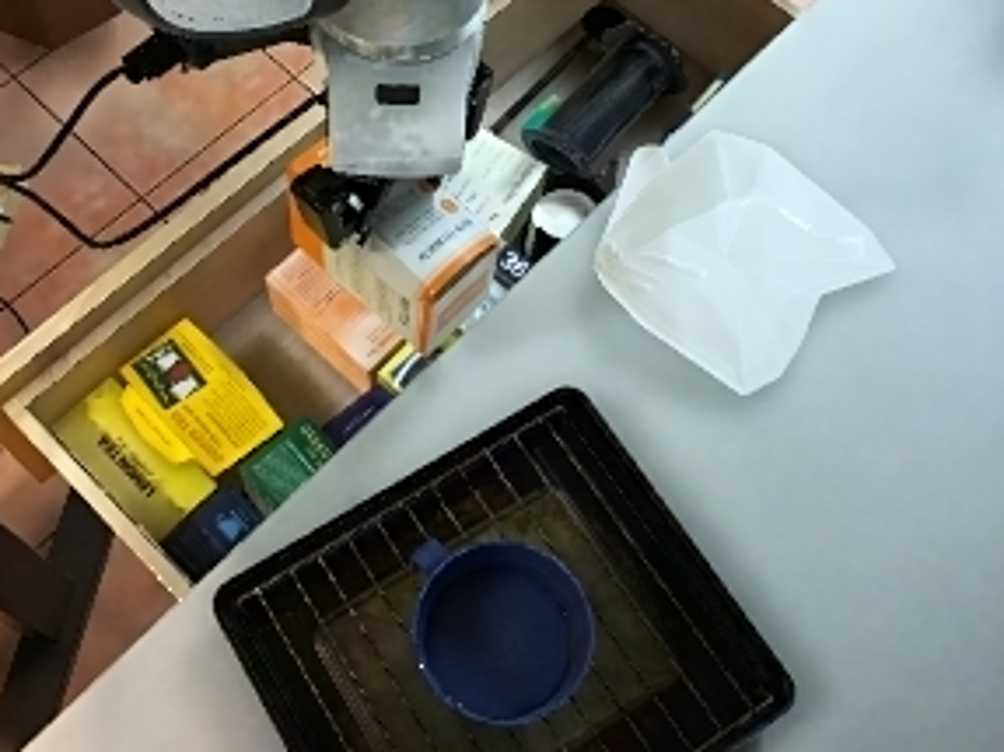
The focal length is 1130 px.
How far does the camera sit from the black cylinder (m)? Tell me briefly.
Depth: 1.105 m.
Can you tell whether the blue cup at (512, 634) is broader than 0.09 m?
yes
Please compare the blue cup at (512, 634) and the yellow tea box at (169, 487) and say which is nearer to the camera. Tell me briefly.
the blue cup
